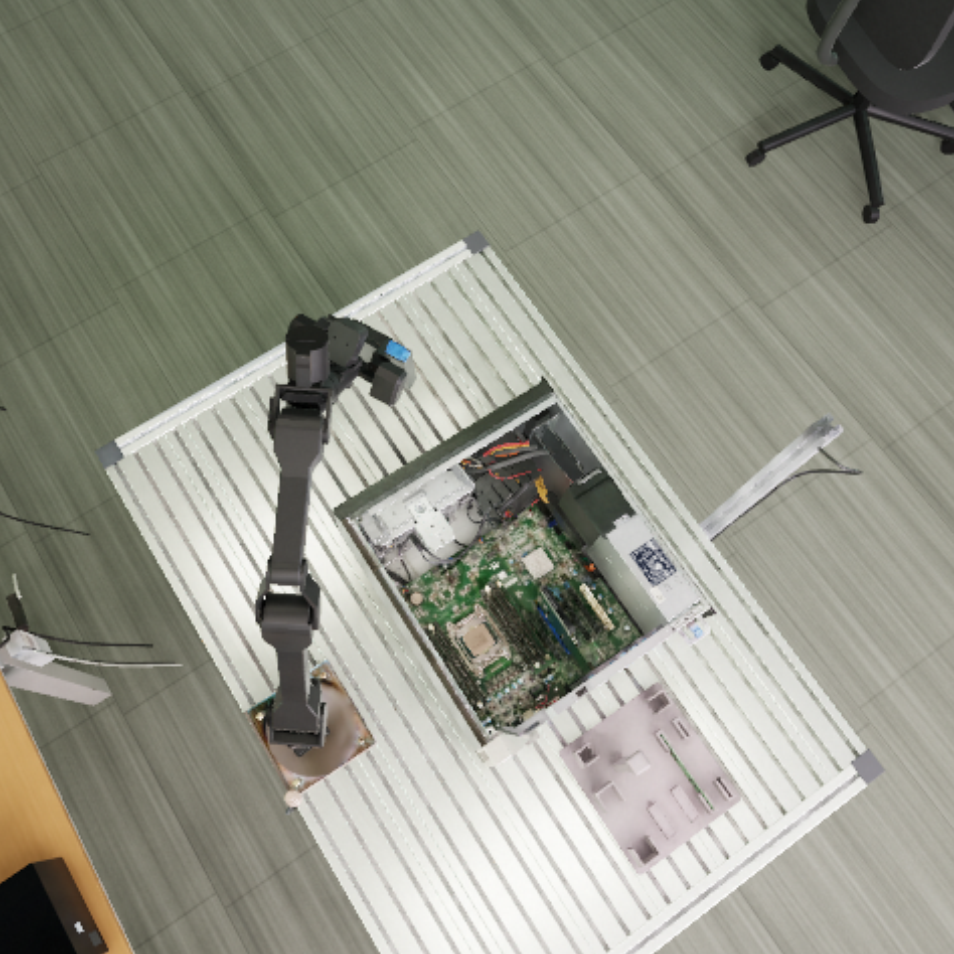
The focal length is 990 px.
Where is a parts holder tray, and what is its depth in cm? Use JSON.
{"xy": [624, 789], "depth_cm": 158.8}
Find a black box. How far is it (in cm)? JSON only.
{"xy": [9, 934], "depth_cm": 142.7}
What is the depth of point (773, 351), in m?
2.735
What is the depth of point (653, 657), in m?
1.668
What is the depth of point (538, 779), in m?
1.598
